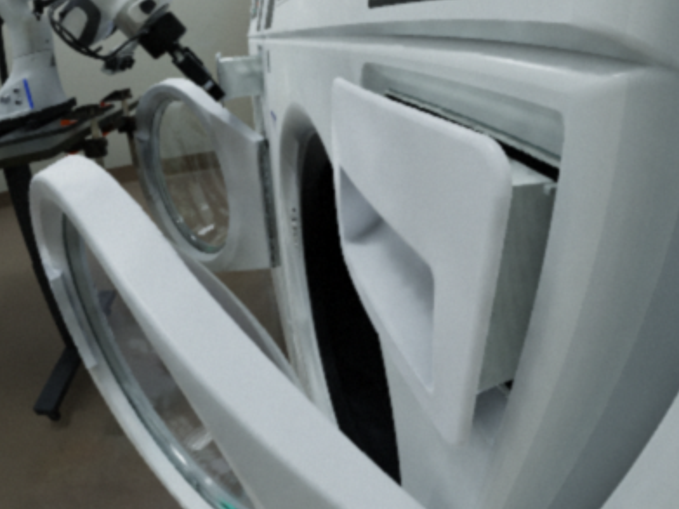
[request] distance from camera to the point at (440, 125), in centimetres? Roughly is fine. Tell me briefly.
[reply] Around 10 cm.
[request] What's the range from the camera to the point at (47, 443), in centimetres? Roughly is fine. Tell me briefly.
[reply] The camera is 95 cm from the point at (47, 443).
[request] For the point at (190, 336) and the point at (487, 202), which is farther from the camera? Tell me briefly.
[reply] The point at (190, 336), it's more distant.
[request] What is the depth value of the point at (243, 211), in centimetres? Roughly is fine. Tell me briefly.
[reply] I'd say 84 cm.
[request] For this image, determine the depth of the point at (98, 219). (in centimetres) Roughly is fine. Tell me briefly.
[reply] Estimated at 24 cm.
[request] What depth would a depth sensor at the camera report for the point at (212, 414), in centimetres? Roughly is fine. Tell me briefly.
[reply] The depth is 20 cm.
